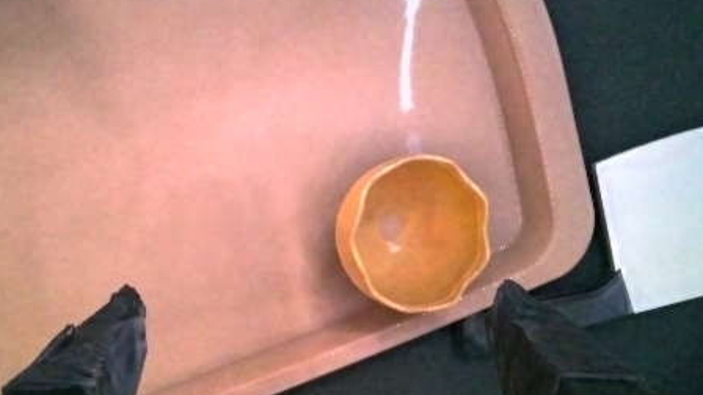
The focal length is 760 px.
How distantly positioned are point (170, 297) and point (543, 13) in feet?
0.455

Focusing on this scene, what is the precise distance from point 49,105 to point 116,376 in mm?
123

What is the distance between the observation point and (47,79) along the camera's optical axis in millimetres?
217

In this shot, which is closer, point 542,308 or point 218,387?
point 542,308

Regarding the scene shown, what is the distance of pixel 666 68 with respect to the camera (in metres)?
0.253

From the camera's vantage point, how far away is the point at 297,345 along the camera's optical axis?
0.227 metres

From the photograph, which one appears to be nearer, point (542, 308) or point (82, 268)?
point (542, 308)

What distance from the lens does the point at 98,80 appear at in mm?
219

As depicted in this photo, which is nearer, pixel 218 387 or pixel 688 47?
pixel 218 387

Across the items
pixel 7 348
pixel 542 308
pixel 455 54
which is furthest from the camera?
pixel 455 54

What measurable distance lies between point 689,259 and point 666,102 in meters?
0.050

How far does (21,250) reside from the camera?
0.216 metres

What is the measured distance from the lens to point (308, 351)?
224 mm

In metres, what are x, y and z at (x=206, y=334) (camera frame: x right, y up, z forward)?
(-0.044, -0.041, 0.226)

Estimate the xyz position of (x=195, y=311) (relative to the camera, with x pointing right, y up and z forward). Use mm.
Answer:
(-47, -34, 225)

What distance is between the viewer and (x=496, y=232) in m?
0.241

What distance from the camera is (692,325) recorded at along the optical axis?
0.256 meters

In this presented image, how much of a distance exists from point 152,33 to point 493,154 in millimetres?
109

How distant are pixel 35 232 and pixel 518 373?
150mm

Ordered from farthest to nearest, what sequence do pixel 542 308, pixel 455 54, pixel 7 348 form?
pixel 455 54, pixel 7 348, pixel 542 308

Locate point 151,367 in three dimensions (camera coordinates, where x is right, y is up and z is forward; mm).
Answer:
(-60, -51, 224)

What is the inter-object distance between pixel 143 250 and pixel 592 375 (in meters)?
0.145

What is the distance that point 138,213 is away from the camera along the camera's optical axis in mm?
220
